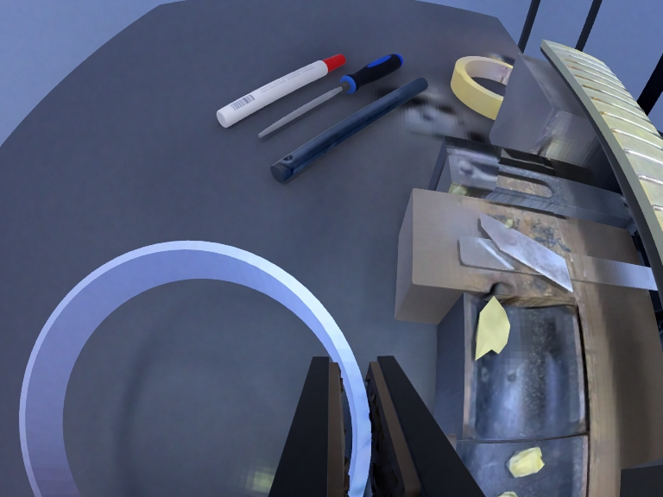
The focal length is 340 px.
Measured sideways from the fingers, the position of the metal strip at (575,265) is 12.0 centimetres right.
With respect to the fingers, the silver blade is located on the right.
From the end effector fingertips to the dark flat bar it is 22.4 centimetres.
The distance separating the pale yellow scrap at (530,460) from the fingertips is 9.3 centimetres.
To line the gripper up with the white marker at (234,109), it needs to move 8.4 centimetres left.
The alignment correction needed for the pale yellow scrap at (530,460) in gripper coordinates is 7.6 centimetres right and 4.9 centimetres down.
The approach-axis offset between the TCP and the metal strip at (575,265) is 6.6 centimetres.
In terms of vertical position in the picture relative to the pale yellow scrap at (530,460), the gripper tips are further up.
